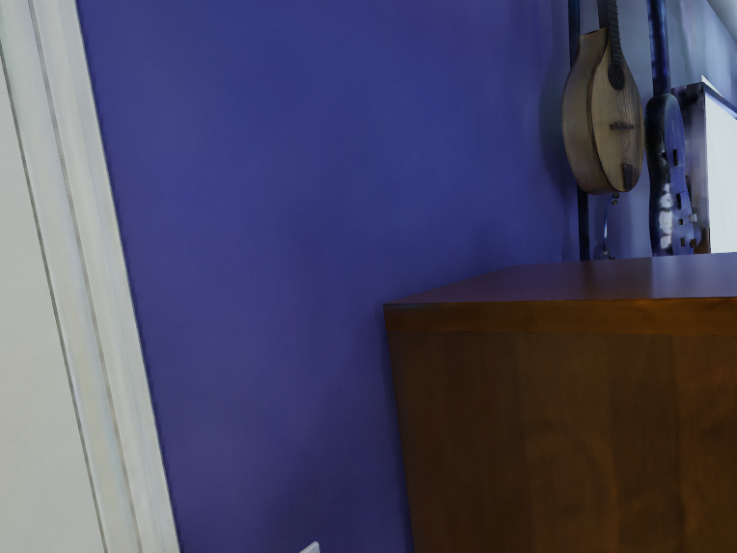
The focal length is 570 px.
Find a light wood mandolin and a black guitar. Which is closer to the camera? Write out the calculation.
Light wood mandolin: at (613, 115), depth: about 110.1 cm
Black guitar: at (665, 142), depth: about 121.7 cm
Comparison: 110.1 < 121.7
Closer to the camera: light wood mandolin
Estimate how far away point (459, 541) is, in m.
0.683
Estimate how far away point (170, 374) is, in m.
0.479
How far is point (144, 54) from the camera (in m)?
0.464
